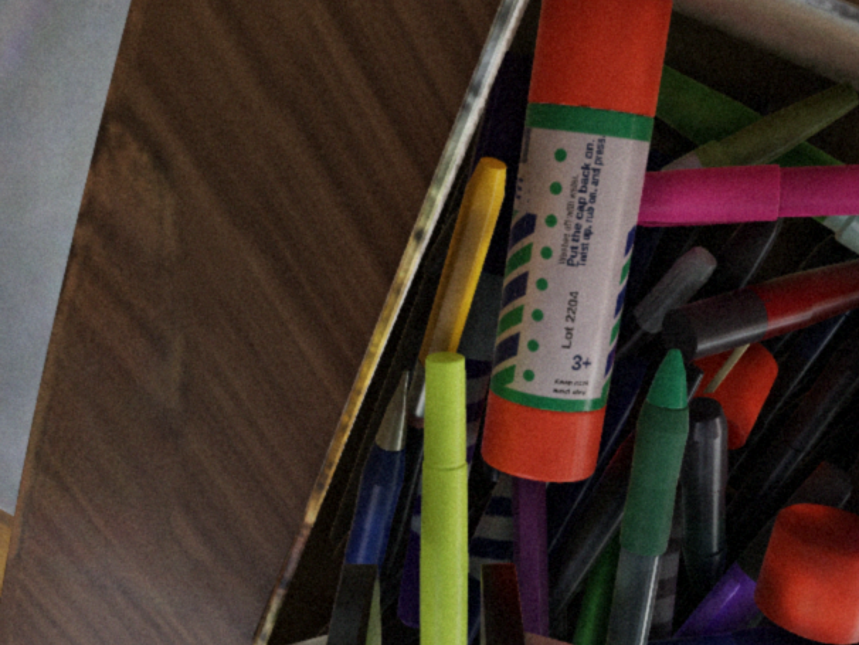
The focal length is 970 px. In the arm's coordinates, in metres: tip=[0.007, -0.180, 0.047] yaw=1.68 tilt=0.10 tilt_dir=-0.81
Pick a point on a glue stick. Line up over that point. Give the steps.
Glue stick: pixel (607, 109)
Spot straight below the gripper: (437, 573)
Offset right in the picture ≈ 0.033 m
Offset up in the picture ≈ 0.097 m
Picture right, in the arm's axes = (cos(yaw), sin(yaw)) = (cos(1.68), sin(1.68)) = (-0.109, 0.994)
Picture up, in the arm's axes = (-sin(yaw), cos(yaw)) = (-0.994, -0.109)
Move = offset right × picture right + offset up × picture up = 0.033 × (-0.109, 0.994) + 0.097 × (-0.994, -0.109) = (-0.100, 0.022) m
Goal = tip + move = (0.007, -0.180) + (-0.100, 0.022) = (-0.093, -0.158) m
Length of the move = √((-0.100)² + 0.022²) = 0.102 m
Lined up before moving (within 0.02 m)? 0.102 ≥ 0.02, so no
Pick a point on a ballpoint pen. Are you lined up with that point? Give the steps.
Ballpoint pen: pixel (641, 502)
Spot straight below the gripper: (437, 573)
Offset right in the picture ≈ 0.044 m
Offset up in the picture ≈ 0.015 m
Picture right, in the arm's axes = (cos(yaw), sin(yaw)) = (cos(1.68), sin(1.68)) = (-0.109, 0.994)
Picture up, in the arm's axes = (-sin(yaw), cos(yaw)) = (-0.994, -0.109)
Move = offset right × picture right + offset up × picture up = 0.044 × (-0.109, 0.994) + 0.015 × (-0.994, -0.109) = (-0.020, 0.042) m
Goal = tip + move = (0.007, -0.180) + (-0.020, 0.042) = (-0.013, -0.138) m
Length of the move = √((-0.020)² + 0.042²) = 0.047 m
Lined up (within 0.02 m)? 0.047 ≥ 0.02, so no
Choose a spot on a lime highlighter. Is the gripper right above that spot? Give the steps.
Lime highlighter: pixel (441, 433)
Spot straight below the gripper: (437, 573)
Offset right in the picture ≈ 0.001 m
Offset up in the picture ≈ 0.032 m
Picture right, in the arm's axes = (cos(yaw), sin(yaw)) = (cos(1.68), sin(1.68)) = (-0.109, 0.994)
Picture up, in the arm's axes = (-sin(yaw), cos(yaw)) = (-0.994, -0.109)
Move = offset right × picture right + offset up × picture up = 0.001 × (-0.109, 0.994) + 0.032 × (-0.994, -0.109) = (-0.032, -0.002) m
Goal = tip + move = (0.007, -0.180) + (-0.032, -0.002) = (-0.025, -0.182) m
Length of the move = √((-0.032)² + (-0.002)²) = 0.032 m
Lined up (within 0.02 m)? 0.032 ≥ 0.02, so no
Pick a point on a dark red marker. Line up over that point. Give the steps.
Dark red marker: pixel (729, 318)
Spot straight below the gripper: (437, 573)
Offset right in the picture ≈ 0.062 m
Offset up in the picture ≈ 0.053 m
Picture right, in the arm's axes = (cos(yaw), sin(yaw)) = (cos(1.68), sin(1.68)) = (-0.109, 0.994)
Picture up, in the arm's axes = (-sin(yaw), cos(yaw)) = (-0.994, -0.109)
Move = offset right × picture right + offset up × picture up = 0.062 × (-0.109, 0.994) + 0.053 × (-0.994, -0.109) = (-0.059, 0.056) m
Goal = tip + move = (0.007, -0.180) + (-0.059, 0.056) = (-0.052, -0.124) m
Length of the move = √((-0.059)² + 0.056²) = 0.081 m
Lined up before moving (within 0.02 m)? 0.081 ≥ 0.02, so no
